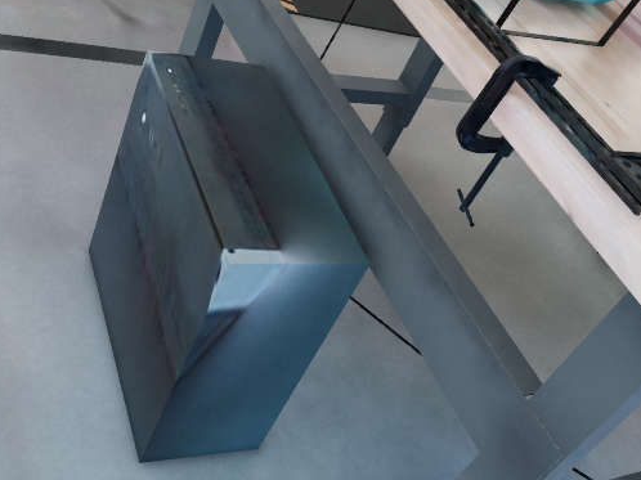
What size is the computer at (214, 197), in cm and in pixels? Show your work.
True size: about 63.4 cm
Opposite edges: (180, 54), (270, 428)
Apparent size = sqrt((270 - 180)^2 + (428 - 54)^2) = 385 px
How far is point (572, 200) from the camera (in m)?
0.821
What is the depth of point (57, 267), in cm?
157.2
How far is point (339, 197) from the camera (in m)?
1.276
